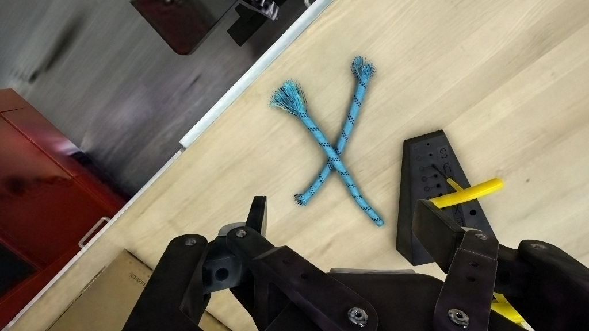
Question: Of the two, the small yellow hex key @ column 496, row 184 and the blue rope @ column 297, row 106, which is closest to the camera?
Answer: The small yellow hex key

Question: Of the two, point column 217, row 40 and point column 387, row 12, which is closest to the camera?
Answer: Point column 387, row 12

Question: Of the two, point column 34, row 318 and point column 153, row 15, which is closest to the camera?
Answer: Point column 153, row 15

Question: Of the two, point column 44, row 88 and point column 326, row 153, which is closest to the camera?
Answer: Point column 326, row 153

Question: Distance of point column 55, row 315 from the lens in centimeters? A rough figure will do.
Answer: About 60 cm

